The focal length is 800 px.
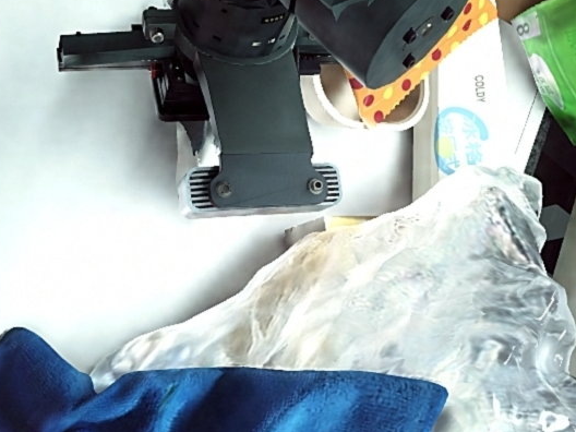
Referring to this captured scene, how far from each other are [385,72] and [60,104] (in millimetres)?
298

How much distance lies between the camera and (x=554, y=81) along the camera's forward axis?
0.74m

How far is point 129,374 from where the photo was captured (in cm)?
46.9

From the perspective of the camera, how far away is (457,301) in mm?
501

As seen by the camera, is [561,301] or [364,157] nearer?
[561,301]

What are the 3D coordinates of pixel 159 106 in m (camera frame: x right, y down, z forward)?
(-0.066, -0.056, 0.411)

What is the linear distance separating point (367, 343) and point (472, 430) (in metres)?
0.08

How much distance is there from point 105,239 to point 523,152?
0.42 metres

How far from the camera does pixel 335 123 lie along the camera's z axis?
61.7 cm

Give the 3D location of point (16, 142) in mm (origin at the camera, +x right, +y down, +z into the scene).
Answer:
(-178, -48, 528)

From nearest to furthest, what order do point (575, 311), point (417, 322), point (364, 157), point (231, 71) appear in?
point (231, 71) < point (417, 322) < point (364, 157) < point (575, 311)

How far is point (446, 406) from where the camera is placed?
43.0cm

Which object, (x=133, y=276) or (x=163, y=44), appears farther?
(x=133, y=276)

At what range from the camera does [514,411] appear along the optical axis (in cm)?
44.3

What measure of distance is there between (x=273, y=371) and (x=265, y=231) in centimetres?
16.9

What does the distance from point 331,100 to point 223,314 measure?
20.9cm

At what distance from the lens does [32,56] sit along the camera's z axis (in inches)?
21.44

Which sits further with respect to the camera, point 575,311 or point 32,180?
point 575,311

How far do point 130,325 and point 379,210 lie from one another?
0.766 feet

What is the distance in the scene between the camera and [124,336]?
1.767ft

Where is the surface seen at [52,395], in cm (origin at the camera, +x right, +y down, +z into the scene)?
(-14.0, 10.7, 47.4)

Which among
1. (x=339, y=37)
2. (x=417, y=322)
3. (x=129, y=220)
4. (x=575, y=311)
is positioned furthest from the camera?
(x=575, y=311)

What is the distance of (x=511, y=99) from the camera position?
2.510ft
